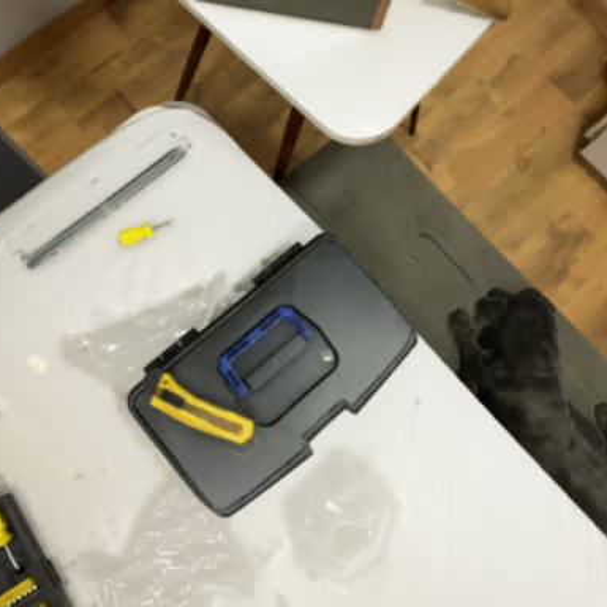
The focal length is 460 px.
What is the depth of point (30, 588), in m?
0.614
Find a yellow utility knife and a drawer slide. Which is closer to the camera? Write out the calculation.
Yellow utility knife: pixel (195, 418), depth ≈ 54.4 cm
Drawer slide: pixel (119, 195), depth ≈ 73.6 cm
Compare the depths: 54.4 < 73.6
Answer: yellow utility knife
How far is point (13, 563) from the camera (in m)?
0.625
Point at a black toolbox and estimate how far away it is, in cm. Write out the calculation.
Pixel: (280, 391)
Endpoints: (167, 460), (380, 286)
Span in pixels = √((380 - 167)² + (460 - 286)²) = 275 px
True span ≈ 34.5 cm
Distance from the camera = focal length × true span / span in pixels = 460 × 34.5 / 275 = 57.7 cm
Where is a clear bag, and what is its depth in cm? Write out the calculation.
Pixel: (334, 490)
Endpoints: (295, 564), (382, 477)
Span in pixels = √((382 - 295)² + (564 - 477)²) = 123 px
True span ≈ 17.7 cm
Distance from the camera = focal length × true span / span in pixels = 460 × 17.7 / 123 = 66.2 cm
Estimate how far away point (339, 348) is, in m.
0.588
